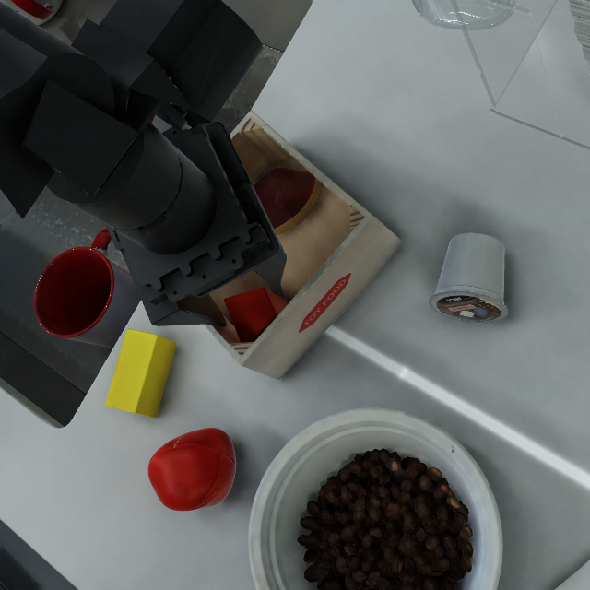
From the camera's point of view, is pixel x=387, y=112 or the small white container at x=459, y=288 farther away?
pixel x=387, y=112

Find the real distance, not the image one, between the coffee beans at x=355, y=493 and pixel x=422, y=82. Use metres. No need to be exact.
They're about 0.30 m apart.

Taking depth into account, what's the distance between the red rounded toy at x=206, y=465 and the small white container at x=459, y=288 (metres)? No need to be exact.
That's roughly 0.20 m.

Looking at this photo, what's the depth of the red rounded toy at x=206, y=465 (metres)? No need to be exact.
Depth: 0.56 m.

depth from camera for the coffee beans at x=355, y=493
Use metres. No need to be exact.
It's about 0.54 m away.

